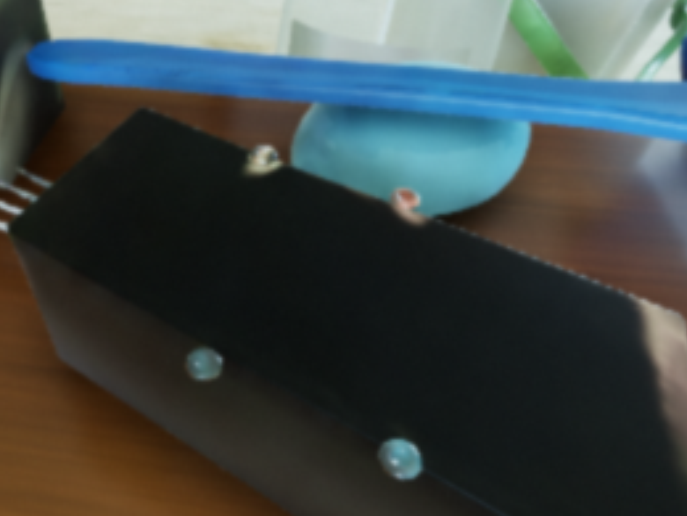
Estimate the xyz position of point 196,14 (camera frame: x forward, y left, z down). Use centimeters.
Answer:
(61.9, 16.2, -26.0)

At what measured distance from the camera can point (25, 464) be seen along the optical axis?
0.108 metres

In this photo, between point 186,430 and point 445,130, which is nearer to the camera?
point 186,430

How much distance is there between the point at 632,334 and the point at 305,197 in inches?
2.09

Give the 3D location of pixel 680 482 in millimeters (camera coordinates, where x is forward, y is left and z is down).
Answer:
(83, -38, 27)

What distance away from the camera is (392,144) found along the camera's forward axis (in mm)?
164

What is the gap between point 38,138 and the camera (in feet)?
0.575

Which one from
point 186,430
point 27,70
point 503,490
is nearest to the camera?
point 503,490

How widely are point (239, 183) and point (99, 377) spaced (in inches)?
2.03

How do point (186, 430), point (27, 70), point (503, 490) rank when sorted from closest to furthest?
point (503, 490), point (186, 430), point (27, 70)

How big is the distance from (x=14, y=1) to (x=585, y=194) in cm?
17.5

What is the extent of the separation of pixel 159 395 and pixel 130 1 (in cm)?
63.7

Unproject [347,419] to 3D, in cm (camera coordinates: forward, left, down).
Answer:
(8.1, 0.1, 2.1)

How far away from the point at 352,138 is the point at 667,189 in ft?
0.326

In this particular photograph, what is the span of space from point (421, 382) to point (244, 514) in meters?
0.049

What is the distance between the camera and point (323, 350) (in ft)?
0.286

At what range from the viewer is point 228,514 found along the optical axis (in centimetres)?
11.0

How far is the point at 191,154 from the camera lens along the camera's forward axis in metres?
0.113

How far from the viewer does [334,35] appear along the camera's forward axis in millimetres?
302

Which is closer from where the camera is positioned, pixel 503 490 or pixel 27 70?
pixel 503 490

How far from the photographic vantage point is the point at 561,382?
9.0 cm

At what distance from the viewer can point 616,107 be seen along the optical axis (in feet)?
0.516
